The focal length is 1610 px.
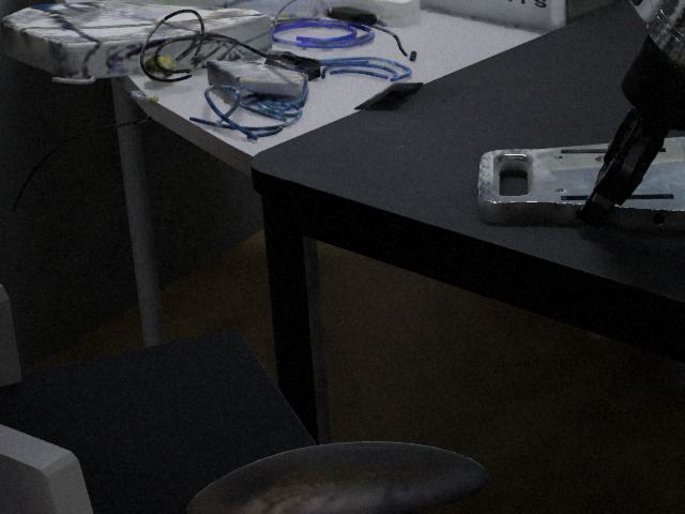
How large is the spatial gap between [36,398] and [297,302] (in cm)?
30.0

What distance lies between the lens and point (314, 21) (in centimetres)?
209.1

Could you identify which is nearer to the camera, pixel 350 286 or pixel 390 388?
pixel 390 388

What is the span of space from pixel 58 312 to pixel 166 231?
0.986ft

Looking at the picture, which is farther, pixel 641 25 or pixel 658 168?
pixel 641 25

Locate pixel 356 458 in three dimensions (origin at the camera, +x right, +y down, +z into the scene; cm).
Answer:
(1.0, 14.7, 117.2)

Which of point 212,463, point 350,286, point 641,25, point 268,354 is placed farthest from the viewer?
point 350,286

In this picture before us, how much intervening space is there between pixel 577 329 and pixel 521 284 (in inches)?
56.48

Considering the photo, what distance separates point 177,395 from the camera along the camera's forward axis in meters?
1.431

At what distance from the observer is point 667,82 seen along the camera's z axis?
1.255 meters

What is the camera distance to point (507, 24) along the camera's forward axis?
2030 millimetres

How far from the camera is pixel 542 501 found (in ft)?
7.627

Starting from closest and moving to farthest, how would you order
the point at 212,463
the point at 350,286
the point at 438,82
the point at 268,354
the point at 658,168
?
the point at 212,463 → the point at 658,168 → the point at 438,82 → the point at 268,354 → the point at 350,286

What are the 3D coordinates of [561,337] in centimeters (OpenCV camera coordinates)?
(37.7, 13.9, 277.9)

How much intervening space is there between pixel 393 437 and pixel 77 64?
873 mm

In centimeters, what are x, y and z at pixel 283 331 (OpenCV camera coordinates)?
(-6.0, 7.5, 163.3)

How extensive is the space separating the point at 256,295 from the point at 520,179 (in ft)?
5.086

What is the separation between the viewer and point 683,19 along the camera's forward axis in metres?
1.225

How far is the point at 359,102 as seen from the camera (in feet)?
5.878

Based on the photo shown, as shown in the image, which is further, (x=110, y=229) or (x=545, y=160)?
(x=110, y=229)

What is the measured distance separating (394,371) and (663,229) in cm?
136.5

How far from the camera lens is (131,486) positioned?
1298mm

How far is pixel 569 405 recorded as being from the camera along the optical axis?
101.13 inches
